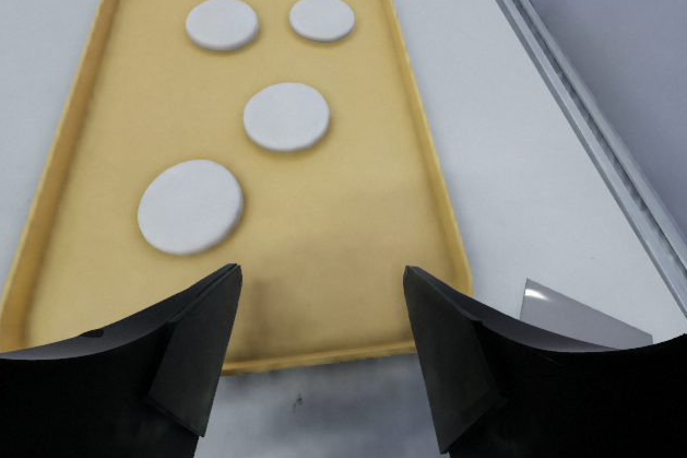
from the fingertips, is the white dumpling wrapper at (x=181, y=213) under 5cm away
No
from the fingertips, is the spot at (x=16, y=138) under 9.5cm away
No
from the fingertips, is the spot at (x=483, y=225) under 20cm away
Yes
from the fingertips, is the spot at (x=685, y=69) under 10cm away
No
